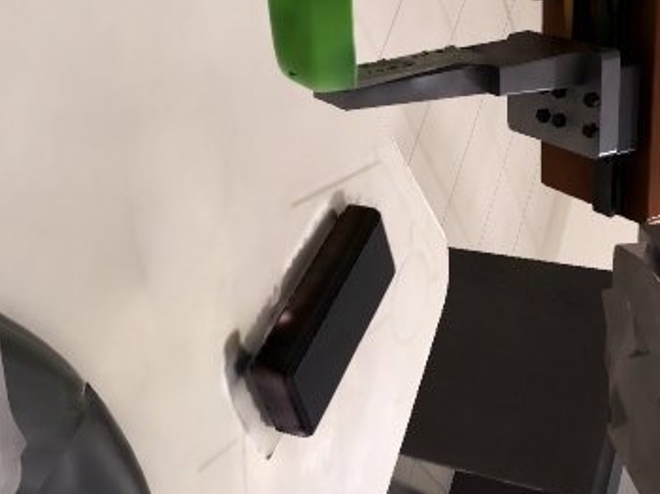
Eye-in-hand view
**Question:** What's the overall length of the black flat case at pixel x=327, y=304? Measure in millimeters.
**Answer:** Probably 148 mm.

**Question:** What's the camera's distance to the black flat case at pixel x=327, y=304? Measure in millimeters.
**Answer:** I'd say 610 mm.

